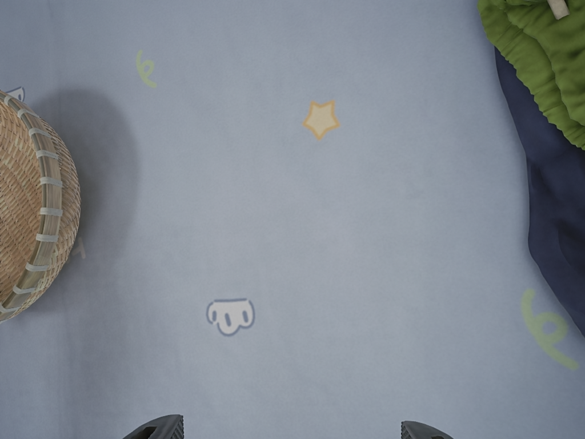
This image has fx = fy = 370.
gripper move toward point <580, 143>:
right by 0.168 m / up by 0.097 m / forward by 0.124 m
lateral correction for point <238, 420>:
left
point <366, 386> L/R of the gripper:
right
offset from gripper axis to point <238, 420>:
left by 0.049 m / down by 0.129 m
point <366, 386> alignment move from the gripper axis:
right by 0.059 m / down by 0.082 m
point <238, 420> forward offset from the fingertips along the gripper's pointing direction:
0.240 m
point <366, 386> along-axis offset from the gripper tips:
0.204 m
